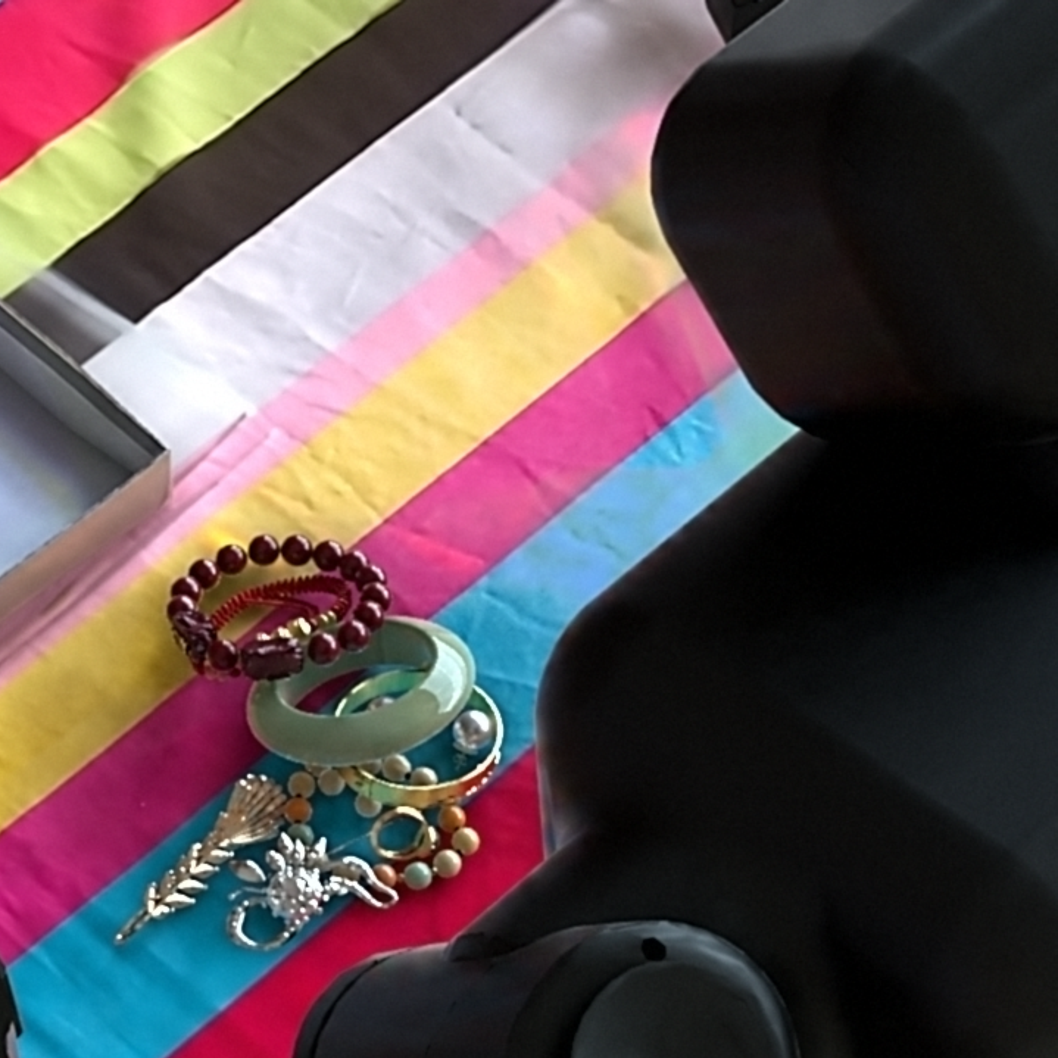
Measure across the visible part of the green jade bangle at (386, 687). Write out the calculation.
Actual size: about 8.3 cm
Edge pixels: (253, 731), (472, 659)
Apparent size = sqrt((472 - 253)^2 + (731 - 659)^2) = 231 px
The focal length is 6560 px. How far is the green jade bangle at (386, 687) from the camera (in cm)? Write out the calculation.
Distance = focal length * actual size / apparent size = 6560 * 8.3 / 231 = 235.7 cm
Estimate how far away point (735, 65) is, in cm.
174.8
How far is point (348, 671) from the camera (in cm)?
240.4
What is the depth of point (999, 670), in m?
1.741
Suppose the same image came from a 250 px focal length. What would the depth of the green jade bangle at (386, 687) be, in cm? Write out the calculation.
Distance = focal length * actual size / apparent size = 250 * 8.3 / 231 = 9.0 cm
